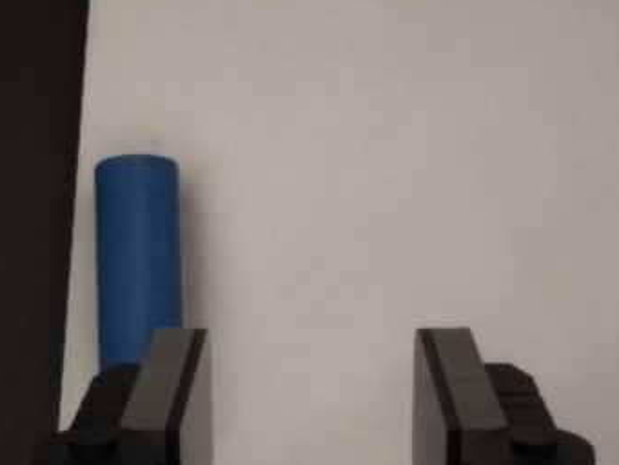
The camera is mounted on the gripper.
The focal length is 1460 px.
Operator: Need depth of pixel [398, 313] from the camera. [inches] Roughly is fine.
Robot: 10
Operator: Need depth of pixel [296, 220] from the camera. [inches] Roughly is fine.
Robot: 10
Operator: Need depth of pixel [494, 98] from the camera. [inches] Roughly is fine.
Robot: 11
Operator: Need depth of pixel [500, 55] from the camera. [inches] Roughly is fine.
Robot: 11
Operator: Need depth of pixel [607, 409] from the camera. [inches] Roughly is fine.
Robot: 10
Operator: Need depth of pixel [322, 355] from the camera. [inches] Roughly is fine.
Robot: 10
